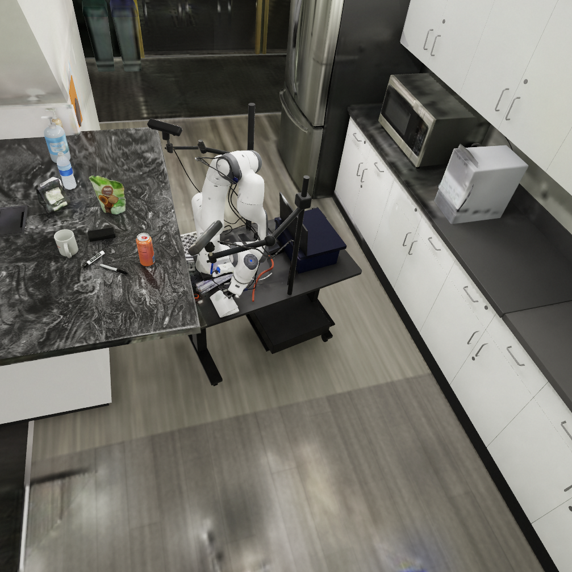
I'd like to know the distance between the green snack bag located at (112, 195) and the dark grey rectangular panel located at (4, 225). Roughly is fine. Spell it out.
Fifty-two centimetres
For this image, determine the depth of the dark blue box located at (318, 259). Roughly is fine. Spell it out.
Two hundred fifty-one centimetres
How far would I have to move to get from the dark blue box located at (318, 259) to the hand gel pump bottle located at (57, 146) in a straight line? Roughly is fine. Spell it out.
One hundred fifty-five centimetres
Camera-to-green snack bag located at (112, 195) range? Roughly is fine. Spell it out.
Two hundred twenty-eight centimetres
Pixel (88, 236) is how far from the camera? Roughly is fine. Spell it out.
Two hundred nineteen centimetres
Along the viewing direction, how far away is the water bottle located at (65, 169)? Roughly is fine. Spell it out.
Two hundred thirty-seven centimetres
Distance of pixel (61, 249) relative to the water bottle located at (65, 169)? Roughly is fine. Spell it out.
Fifty-two centimetres
